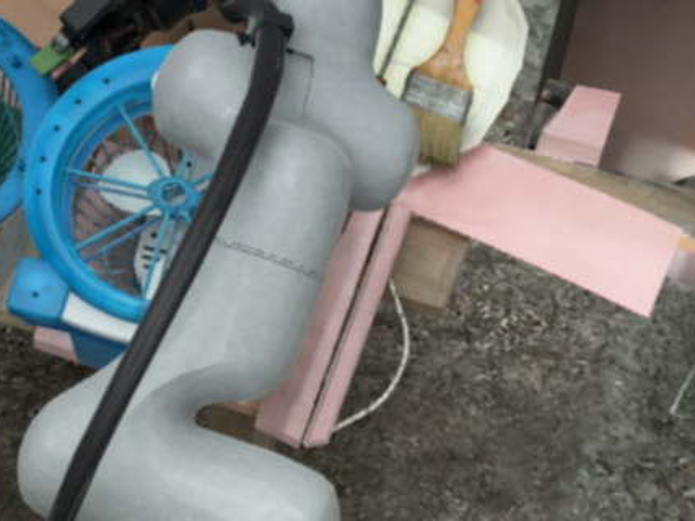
What's the distance from my viewpoint to the paintbrush @ (435, 105)?
A. 4.9 metres B. 2.8 metres
-> B
From the camera's point of view, is the narrow pink slat @ (365, 305) more than 1.2 metres away?
A. No B. Yes
-> B
What's the z-distance of pixel (316, 218) from the camera?
A. 4.2 metres B. 8.0 metres C. 2.2 metres
-> C
How far does the camera sit from the long pink strip @ (643, 243)?
A. 4.0 metres B. 5.6 metres C. 2.8 metres D. 7.9 metres
-> C
Estimate the true distance between the long pink strip @ (643, 243) and the narrow pink slat @ (365, 305).
A. 0.3 metres B. 0.1 metres C. 0.5 metres D. 0.2 metres
-> A
How far do you reckon pixel (292, 249) is from the paintbrush @ (435, 105)?
A. 1.2 metres B. 0.2 metres C. 0.3 metres D. 0.6 metres
-> D
How distant is pixel (275, 476) from pixel (17, 54)?
A. 0.3 metres B. 0.7 metres
-> B
So how far away from us is pixel (466, 87) in this picture?
A. 1.4 metres B. 0.7 metres C. 2.8 metres
-> C
